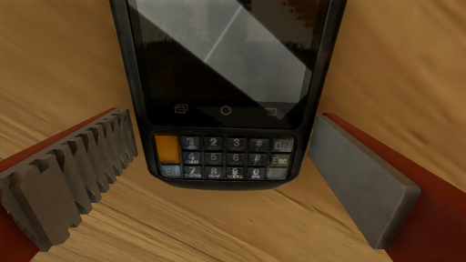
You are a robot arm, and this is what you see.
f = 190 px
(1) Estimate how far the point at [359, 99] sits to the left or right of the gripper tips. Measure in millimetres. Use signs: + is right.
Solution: +68
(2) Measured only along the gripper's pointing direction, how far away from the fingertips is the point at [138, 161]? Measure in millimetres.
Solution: 25
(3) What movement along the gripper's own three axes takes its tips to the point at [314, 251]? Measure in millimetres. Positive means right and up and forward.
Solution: (+67, -112, +25)
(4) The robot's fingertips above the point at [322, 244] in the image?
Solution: yes
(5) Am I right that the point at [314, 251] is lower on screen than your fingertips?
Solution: yes
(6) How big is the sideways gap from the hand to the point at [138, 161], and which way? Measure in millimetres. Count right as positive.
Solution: -51
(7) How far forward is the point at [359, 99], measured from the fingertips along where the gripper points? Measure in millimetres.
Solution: 25
